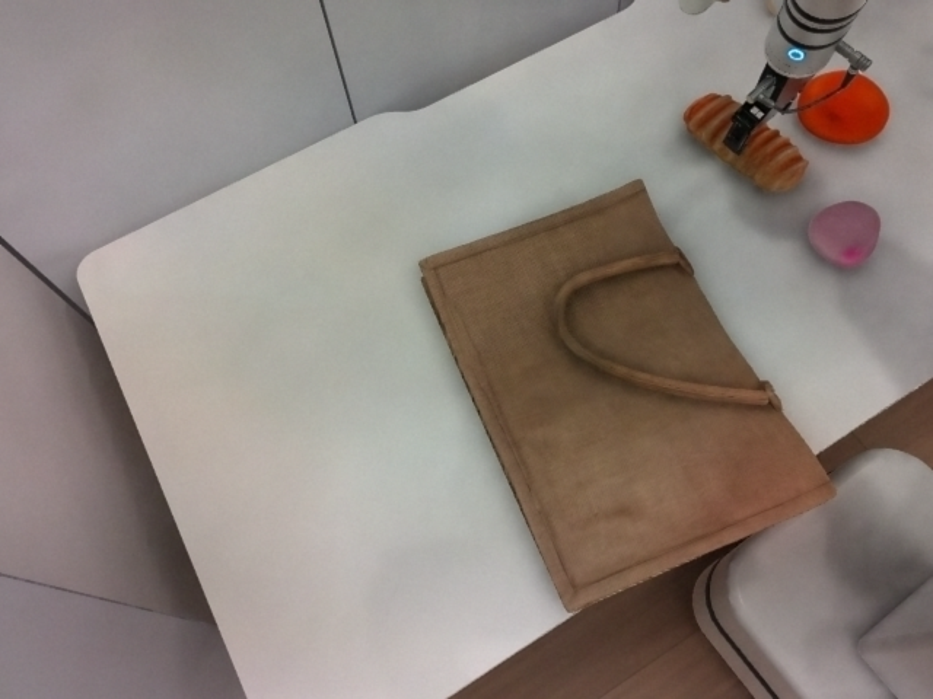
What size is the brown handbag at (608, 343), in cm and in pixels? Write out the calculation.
Real size ≈ 36.6 cm
Edges: (552, 214), (702, 554)
Size in the image = √((702 - 552)² + (554 - 214)²) = 372 px
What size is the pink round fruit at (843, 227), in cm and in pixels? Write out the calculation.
Real size ≈ 6.5 cm
Edges: (823, 208), (870, 254)
Size in the image = √((870 - 823)² + (254 - 208)²) = 66 px
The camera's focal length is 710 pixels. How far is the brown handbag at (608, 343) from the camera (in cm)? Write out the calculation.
Depth = focal length × real size / size in the image = 710 × 36.6 / 372 = 69.9 cm
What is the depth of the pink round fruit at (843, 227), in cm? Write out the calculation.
Depth = focal length × real size / size in the image = 710 × 6.5 / 66 = 69.9 cm
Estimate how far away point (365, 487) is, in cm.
67.4
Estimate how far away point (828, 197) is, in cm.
78.3
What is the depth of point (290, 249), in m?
0.797
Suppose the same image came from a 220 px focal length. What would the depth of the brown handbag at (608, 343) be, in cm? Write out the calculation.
Depth = focal length × real size / size in the image = 220 × 36.6 / 372 = 21.6 cm
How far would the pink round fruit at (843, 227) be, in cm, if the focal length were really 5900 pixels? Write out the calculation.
Depth = focal length × real size / size in the image = 5900 × 6.5 / 66 = 581.1 cm
